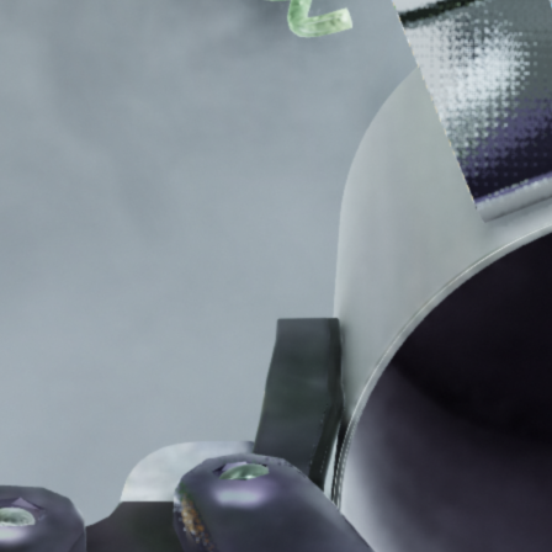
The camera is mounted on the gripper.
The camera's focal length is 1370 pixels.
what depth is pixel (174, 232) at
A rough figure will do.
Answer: 26 cm.
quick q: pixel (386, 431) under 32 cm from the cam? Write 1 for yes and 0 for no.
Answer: 1
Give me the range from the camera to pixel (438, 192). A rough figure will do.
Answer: 15 cm.
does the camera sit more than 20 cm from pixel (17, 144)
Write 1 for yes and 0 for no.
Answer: 1
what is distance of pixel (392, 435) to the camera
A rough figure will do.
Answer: 20 cm.
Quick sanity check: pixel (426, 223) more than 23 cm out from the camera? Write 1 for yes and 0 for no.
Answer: 0
